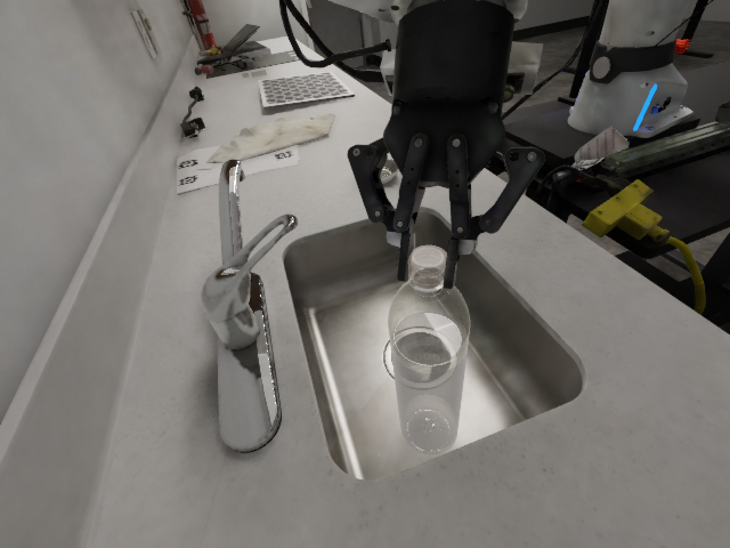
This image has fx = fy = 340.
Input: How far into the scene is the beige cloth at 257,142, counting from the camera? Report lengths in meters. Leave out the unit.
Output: 0.889
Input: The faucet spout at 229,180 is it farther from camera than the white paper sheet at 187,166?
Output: no
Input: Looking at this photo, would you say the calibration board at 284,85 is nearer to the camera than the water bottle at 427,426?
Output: no
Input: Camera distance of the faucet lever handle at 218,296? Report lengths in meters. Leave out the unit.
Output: 0.336
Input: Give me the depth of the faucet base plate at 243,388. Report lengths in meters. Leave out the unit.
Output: 0.349
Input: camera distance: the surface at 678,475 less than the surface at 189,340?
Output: yes
